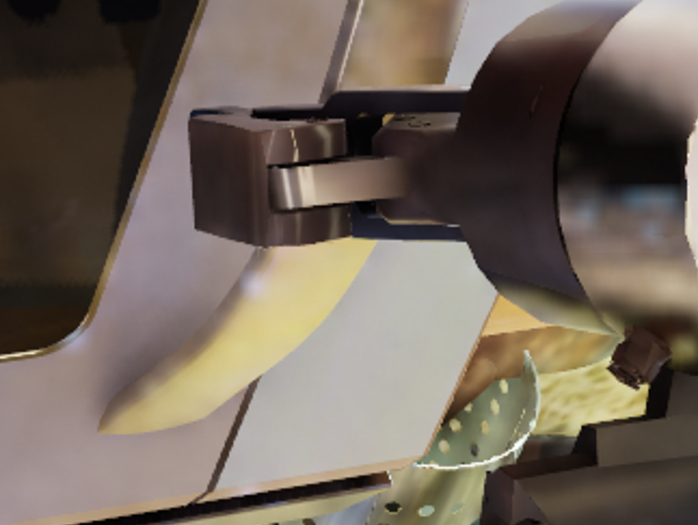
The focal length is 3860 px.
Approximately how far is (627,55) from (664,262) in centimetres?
4.7

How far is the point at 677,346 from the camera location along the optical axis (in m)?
0.789

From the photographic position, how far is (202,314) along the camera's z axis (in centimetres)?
105.0

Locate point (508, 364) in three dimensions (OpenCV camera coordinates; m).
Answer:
(0.072, 0.046, 1.749)

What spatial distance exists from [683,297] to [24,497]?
354mm

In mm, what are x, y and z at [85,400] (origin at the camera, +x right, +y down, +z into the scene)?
(-72, 38, 1057)

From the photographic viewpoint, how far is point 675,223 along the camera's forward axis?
76.1 centimetres

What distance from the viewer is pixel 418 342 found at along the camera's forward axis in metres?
1.106

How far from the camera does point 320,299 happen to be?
100.3cm

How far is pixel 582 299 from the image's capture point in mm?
822

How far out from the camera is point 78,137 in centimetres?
97.2

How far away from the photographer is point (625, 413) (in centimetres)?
194.3

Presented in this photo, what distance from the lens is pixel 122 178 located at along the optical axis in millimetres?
993

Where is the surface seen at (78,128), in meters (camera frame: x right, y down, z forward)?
(-0.068, -0.034, 0.970)

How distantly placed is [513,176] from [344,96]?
8.3 cm
